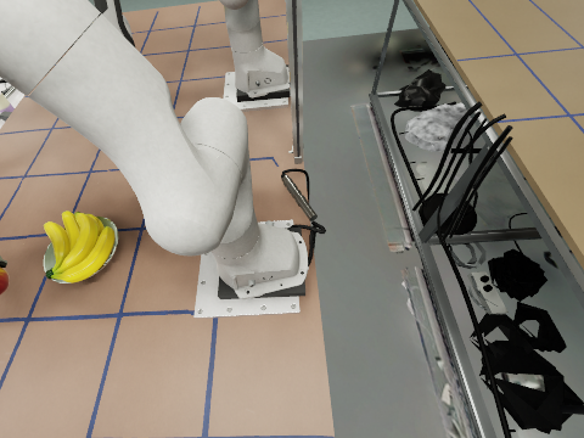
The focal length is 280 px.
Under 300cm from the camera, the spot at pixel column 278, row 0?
Yes.
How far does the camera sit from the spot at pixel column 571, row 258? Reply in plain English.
73.8cm.
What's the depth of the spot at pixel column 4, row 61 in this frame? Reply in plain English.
That's 22.1cm.
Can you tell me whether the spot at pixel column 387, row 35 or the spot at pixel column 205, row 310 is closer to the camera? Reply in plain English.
That would be the spot at pixel column 205, row 310.
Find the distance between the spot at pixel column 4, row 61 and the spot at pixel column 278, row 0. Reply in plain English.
Looks like 167.1cm.
